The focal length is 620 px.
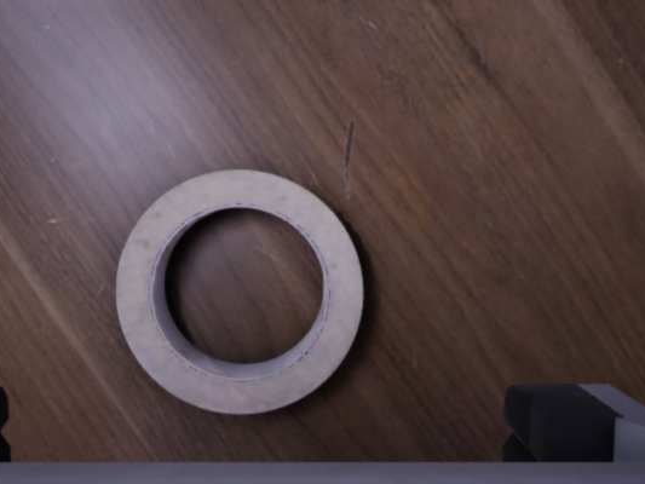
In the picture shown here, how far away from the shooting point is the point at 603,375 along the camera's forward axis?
0.318 meters

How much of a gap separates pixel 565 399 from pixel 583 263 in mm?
246

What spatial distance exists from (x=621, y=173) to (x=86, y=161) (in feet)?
0.864

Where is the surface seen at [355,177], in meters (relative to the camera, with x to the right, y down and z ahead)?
(0.016, -0.032, 0.305)

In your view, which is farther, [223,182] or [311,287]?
[311,287]

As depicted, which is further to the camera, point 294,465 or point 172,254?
point 172,254

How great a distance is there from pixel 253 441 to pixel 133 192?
5.46 inches

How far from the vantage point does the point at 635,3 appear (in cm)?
30.4

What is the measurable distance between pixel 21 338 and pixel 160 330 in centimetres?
7.9

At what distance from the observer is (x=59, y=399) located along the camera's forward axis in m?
0.308

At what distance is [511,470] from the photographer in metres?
0.044

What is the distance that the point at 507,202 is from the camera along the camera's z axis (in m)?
0.309

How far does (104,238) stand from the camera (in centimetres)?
30.2

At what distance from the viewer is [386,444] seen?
1.038ft

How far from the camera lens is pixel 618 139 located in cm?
30.9

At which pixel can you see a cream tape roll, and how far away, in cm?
(212, 378), 28.5 cm

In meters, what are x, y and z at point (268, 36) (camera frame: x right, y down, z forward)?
(-0.026, -0.099, 0.298)

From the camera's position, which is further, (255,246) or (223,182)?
(255,246)
